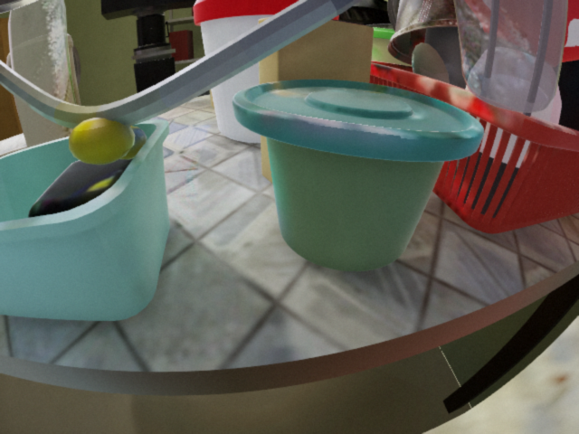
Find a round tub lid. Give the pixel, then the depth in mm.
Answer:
(340, 111), 112 mm

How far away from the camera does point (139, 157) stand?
0.106 metres

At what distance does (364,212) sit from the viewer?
11.7 cm

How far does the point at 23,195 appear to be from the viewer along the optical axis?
0.501ft

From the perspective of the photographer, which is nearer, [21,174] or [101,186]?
[101,186]

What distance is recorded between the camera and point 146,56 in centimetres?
71.8

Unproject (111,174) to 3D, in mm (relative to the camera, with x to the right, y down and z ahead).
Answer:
(-88, -21, 120)

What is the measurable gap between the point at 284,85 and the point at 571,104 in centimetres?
33.7

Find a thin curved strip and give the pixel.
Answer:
[207,78]

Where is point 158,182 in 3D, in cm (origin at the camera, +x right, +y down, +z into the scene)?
(-7.2, -1.9, 14.3)

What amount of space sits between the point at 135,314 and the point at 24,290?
0.060 meters

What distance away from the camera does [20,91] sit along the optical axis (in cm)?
9.8

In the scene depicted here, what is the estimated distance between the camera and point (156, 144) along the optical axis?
12.2 cm

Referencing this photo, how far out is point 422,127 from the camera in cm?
10.4

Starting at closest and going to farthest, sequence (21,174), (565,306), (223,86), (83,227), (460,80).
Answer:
1. (83,227)
2. (21,174)
3. (460,80)
4. (223,86)
5. (565,306)

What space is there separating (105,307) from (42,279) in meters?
0.032

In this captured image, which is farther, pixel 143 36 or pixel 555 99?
pixel 143 36

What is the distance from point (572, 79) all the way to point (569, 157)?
0.177 m

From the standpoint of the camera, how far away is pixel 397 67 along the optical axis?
31.6 centimetres
